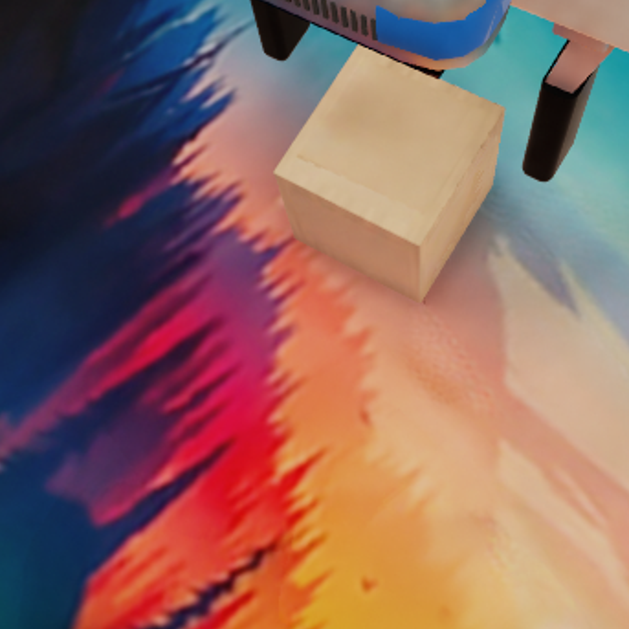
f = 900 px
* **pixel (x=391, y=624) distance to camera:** 31.9 centimeters
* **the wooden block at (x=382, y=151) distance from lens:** 31.3 centimeters
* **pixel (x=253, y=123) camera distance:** 39.0 centimeters
